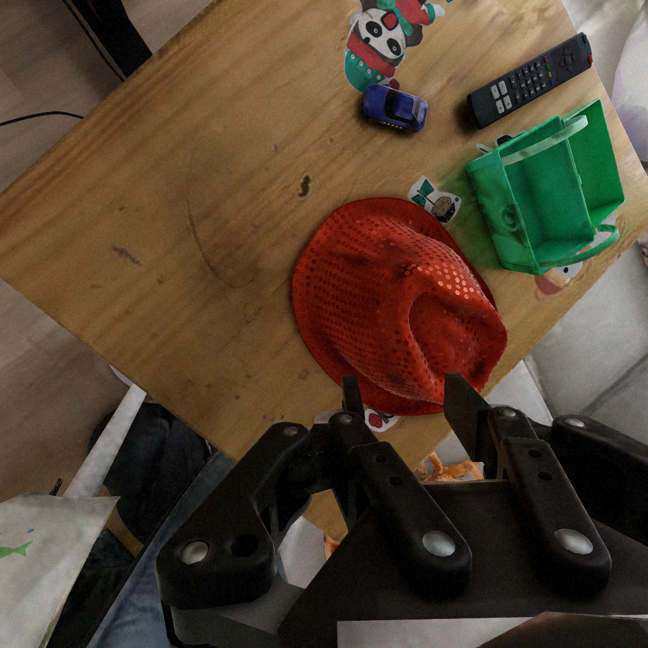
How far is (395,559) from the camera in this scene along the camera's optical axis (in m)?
0.074

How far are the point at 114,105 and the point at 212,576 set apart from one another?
375mm

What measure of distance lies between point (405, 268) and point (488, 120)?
212 mm

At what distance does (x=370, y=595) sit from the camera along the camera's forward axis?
6.7 centimetres

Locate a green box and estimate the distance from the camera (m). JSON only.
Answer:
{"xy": [529, 190], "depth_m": 0.430}

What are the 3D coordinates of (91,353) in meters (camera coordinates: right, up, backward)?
(-0.762, -0.096, -1.213)

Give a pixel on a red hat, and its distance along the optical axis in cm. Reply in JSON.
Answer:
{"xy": [437, 311], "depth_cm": 32.2}

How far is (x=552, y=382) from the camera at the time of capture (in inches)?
46.19

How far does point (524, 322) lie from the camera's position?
1.525ft

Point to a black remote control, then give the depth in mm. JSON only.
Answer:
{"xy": [482, 115], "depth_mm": 384}

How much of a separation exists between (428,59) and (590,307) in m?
1.080

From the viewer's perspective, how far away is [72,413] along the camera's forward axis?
1.230 metres

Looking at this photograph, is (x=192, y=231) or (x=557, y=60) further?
(x=557, y=60)

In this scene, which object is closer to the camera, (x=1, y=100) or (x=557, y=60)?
(x=557, y=60)

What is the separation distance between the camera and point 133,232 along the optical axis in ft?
1.109

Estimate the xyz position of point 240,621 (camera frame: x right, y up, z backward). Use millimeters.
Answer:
(-16, -56, -69)

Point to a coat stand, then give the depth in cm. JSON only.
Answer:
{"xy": [92, 466], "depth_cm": 54.2}

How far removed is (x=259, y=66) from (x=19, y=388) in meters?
1.314

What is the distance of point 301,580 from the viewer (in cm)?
106.6

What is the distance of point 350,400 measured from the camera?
0.142 metres

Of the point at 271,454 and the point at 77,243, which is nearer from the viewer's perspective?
the point at 271,454
